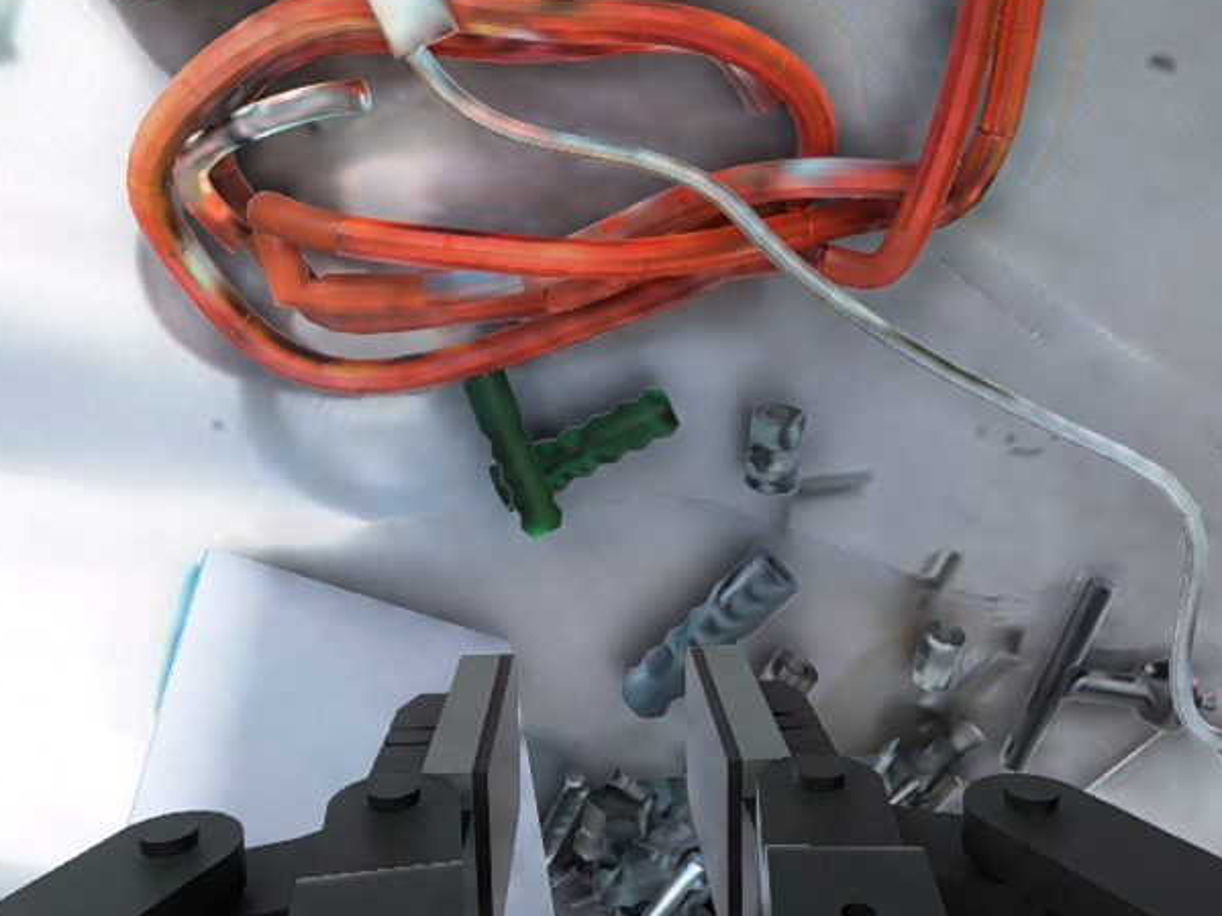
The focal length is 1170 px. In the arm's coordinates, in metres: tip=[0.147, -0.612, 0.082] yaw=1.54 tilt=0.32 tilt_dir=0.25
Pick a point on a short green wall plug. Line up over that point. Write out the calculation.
Short green wall plug: pixel (539, 502)
Spot straight below the gripper: (556, 472)
Gap right in the picture ≈ -0.003 m
Gap up in the picture ≈ -0.001 m
Picture right, in the arm's axes = (cos(yaw), sin(yaw)) = (cos(1.54), sin(1.54)) = (0.031, 1.000)
Picture up, in the arm's axes = (-sin(yaw), cos(yaw)) = (-1.000, 0.031)
Move = gap right * picture right + gap up * picture up = -0.003 * (0.031, 1.000) + (-0.001) * (-1.000, 0.031) = (0.001, -0.003) m
Goal = tip + move = (0.147, -0.612) + (0.001, -0.003) = (0.148, -0.615) m
Distance to move = sqrt(0.001^2 + (-0.003)^2) = 0.003 m
Lined up before the move (within 0.02 m)? 0.003 < 0.02, so yes
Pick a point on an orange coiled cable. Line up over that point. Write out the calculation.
Orange coiled cable: pixel (502, 284)
Spot straight below the gripper: (556, 472)
Gap right in the picture ≈ -0.007 m
Gap up in the picture ≈ 0.037 m
Picture right, in the arm's axes = (cos(yaw), sin(yaw)) = (cos(1.54), sin(1.54)) = (0.031, 1.000)
Picture up, in the arm's axes = (-sin(yaw), cos(yaw)) = (-1.000, 0.031)
Move = gap right * picture right + gap up * picture up = -0.007 * (0.031, 1.000) + 0.037 * (-1.000, 0.031) = (-0.037, -0.006) m
Goal = tip + move = (0.147, -0.612) + (-0.037, -0.006) = (0.110, -0.618) m
Distance to move = sqrt((-0.037)^2 + (-0.006)^2) = 0.037 m
Lined up before the move (within 0.02 m)? 0.037 >= 0.02, so no
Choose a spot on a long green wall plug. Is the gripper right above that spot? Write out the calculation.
Long green wall plug: pixel (647, 417)
Spot straight below the gripper: (556, 472)
Gap right in the picture ≈ 0.017 m
Gap up in the picture ≈ 0.010 m
Picture right, in the arm's axes = (cos(yaw), sin(yaw)) = (cos(1.54), sin(1.54)) = (0.031, 1.000)
Picture up, in the arm's axes = (-sin(yaw), cos(yaw)) = (-1.000, 0.031)
Move = gap right * picture right + gap up * picture up = 0.017 * (0.031, 1.000) + 0.010 * (-1.000, 0.031) = (-0.009, 0.017) m
Goal = tip + move = (0.147, -0.612) + (-0.009, 0.017) = (0.138, -0.595) m
Distance to move = sqrt((-0.009)^2 + 0.017^2) = 0.019 m
Lined up (within 0.02 m)? 0.019 < 0.02, so yes
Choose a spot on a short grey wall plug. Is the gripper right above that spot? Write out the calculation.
Short grey wall plug: pixel (764, 474)
Spot straight below the gripper: (556, 472)
Gap right in the picture ≈ 0.039 m
Gap up in the picture ≈ -0.004 m
Picture right, in the arm's axes = (cos(yaw), sin(yaw)) = (cos(1.54), sin(1.54)) = (0.031, 1.000)
Picture up, in the arm's axes = (-sin(yaw), cos(yaw)) = (-1.000, 0.031)
Move = gap right * picture right + gap up * picture up = 0.039 * (0.031, 1.000) + (-0.004) * (-1.000, 0.031) = (0.005, 0.039) m
Goal = tip + move = (0.147, -0.612) + (0.005, 0.039) = (0.152, -0.573) m
Distance to move = sqrt(0.005^2 + 0.039^2) = 0.039 m
Lined up (within 0.02 m)? 0.039 >= 0.02, so no
